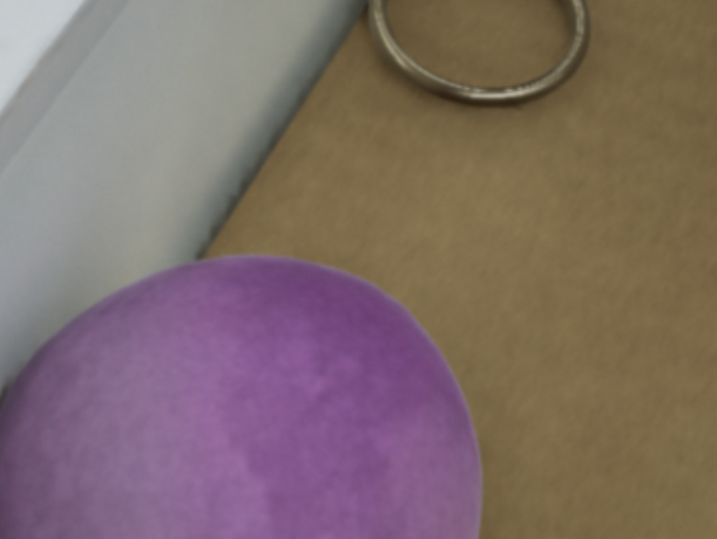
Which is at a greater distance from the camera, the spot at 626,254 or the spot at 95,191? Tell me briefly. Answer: The spot at 626,254, I'd say.
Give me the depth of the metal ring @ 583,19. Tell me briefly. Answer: Close to 46.6 centimeters.
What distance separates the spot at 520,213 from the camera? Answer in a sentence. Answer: The depth is 44.5 centimeters.
